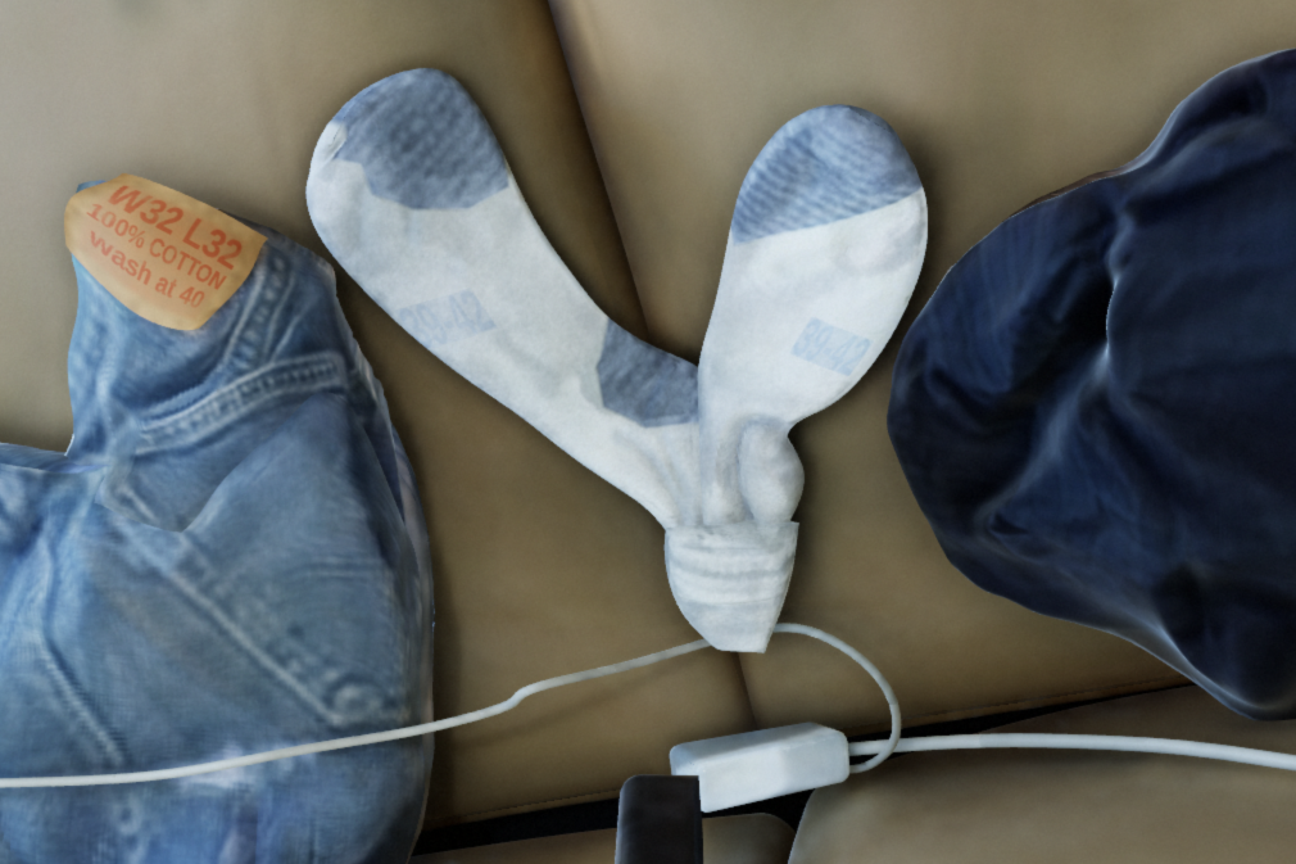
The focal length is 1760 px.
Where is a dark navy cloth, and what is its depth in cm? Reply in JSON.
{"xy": [1250, 304], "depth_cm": 58.5}
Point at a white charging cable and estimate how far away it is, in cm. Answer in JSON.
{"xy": [32, 781], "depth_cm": 72.1}
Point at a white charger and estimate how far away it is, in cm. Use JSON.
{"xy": [809, 760], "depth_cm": 80.6}
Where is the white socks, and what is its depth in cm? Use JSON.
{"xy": [801, 284], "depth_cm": 71.4}
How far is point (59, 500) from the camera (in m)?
0.694
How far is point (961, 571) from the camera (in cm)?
74.5
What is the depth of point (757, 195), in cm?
69.8
